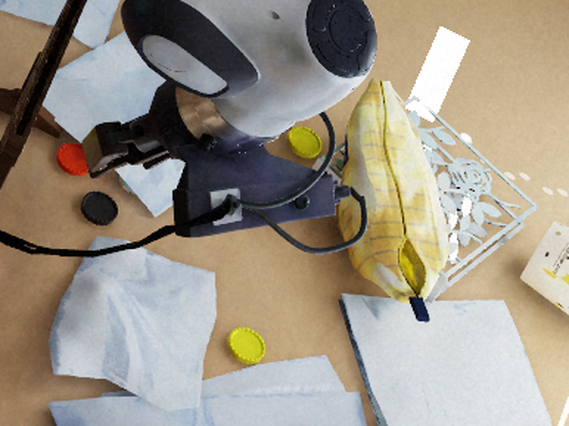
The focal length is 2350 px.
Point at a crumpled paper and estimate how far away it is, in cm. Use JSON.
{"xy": [111, 292], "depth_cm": 194.2}
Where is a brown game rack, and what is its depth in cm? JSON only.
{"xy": [8, 156], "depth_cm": 172.2}
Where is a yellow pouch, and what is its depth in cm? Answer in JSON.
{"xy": [400, 174], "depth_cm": 205.1}
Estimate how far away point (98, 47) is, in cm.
214.7
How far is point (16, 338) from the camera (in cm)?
190.8
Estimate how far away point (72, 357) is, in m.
1.88
